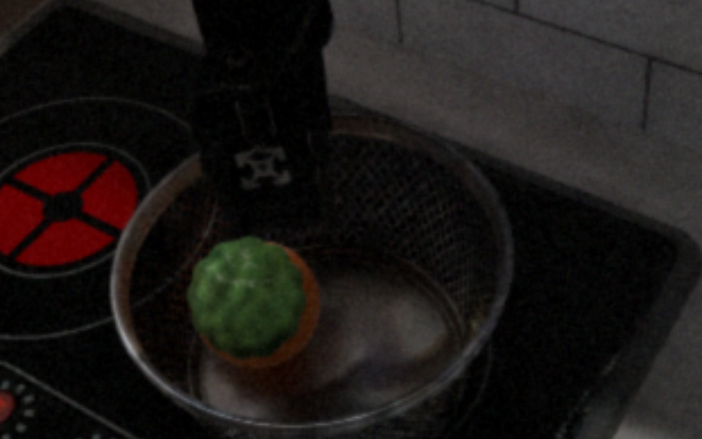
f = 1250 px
Prompt: In the actual world, the spot at (528, 417) is how far from the spot at (50, 175), in m?
Response: 0.188 meters.

Prompt: Which is nearer to the camera, would you say: the toy vegetable at (247, 277) or the spot at (644, 195)?
Response: The toy vegetable at (247, 277).

Prompt: Verify: the spot at (50, 175) has smaller depth from the camera than the silver mesh basket at (374, 358). Write 1 for yes and 0 for no.
Response: 0

Prompt: Does the spot at (55, 254) appear closer to the camera than the spot at (528, 417) in this picture? Write 1 for yes and 0 for no.
Response: 0

